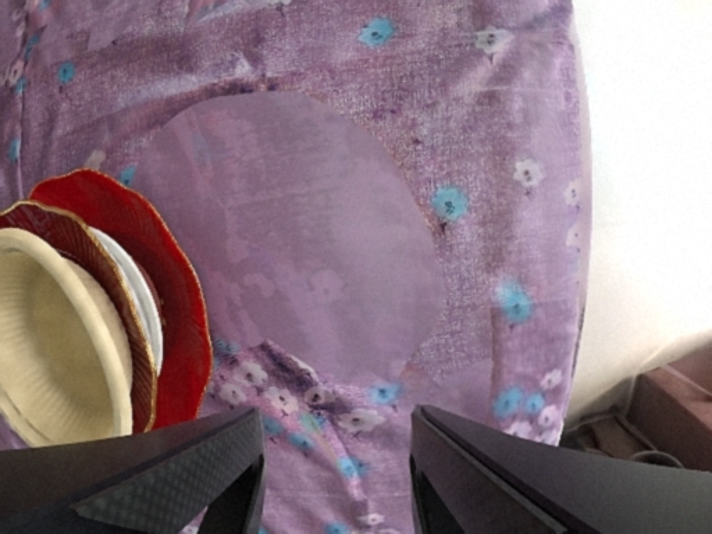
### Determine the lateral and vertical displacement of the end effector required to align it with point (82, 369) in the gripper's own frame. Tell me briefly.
The gripper should go 178mm to the left and 45mm down.

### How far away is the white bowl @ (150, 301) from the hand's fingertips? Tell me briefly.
That's about 180mm.

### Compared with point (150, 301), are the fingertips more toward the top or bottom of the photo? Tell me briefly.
The fingertips are nearer the bottom of the photo than point (150, 301).

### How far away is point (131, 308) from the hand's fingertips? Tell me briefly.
That's about 141mm.

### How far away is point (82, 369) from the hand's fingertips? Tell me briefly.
That's about 214mm.

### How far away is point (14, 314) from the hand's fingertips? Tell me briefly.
That's about 255mm.

